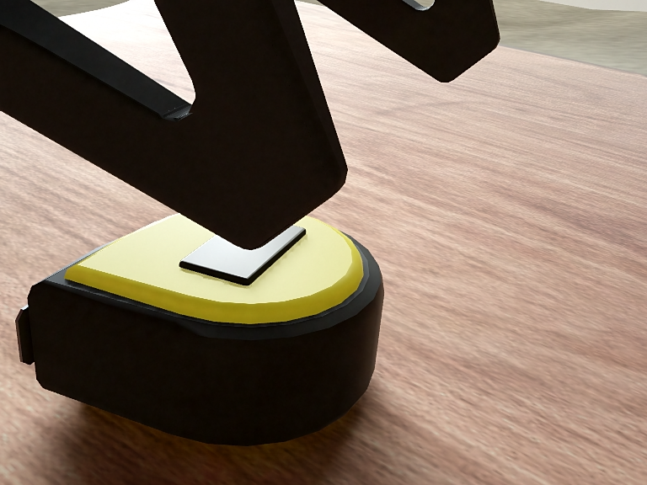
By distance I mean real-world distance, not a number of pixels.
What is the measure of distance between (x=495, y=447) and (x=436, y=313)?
2.34 inches

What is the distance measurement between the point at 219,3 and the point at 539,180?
29.8 cm

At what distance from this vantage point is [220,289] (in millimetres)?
161

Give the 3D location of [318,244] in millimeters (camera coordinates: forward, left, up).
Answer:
(184, 1, -1)

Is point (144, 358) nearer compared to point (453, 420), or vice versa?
point (144, 358)

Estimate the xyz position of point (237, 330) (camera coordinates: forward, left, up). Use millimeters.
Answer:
(153, 18, -18)

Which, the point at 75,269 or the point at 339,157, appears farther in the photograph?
the point at 75,269

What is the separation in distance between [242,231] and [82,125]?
1.9 cm

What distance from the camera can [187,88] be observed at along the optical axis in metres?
0.437

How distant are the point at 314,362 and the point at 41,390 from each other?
0.072 metres

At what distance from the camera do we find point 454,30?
15.2 cm

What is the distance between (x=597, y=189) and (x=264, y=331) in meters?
0.232

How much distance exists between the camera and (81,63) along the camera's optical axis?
7.4 cm

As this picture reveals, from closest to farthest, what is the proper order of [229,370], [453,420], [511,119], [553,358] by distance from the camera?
[229,370] → [453,420] → [553,358] → [511,119]

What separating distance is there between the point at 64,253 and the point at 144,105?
186mm

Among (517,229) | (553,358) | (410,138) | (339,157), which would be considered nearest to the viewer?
(339,157)

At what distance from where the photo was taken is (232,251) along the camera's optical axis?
6.85 inches

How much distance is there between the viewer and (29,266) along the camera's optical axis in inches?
9.30

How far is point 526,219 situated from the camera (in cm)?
30.1

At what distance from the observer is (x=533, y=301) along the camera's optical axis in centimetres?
24.1

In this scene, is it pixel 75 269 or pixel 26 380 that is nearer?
pixel 75 269

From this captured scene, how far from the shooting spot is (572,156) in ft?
1.243

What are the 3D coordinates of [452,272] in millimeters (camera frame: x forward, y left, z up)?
(255, -44, -10)
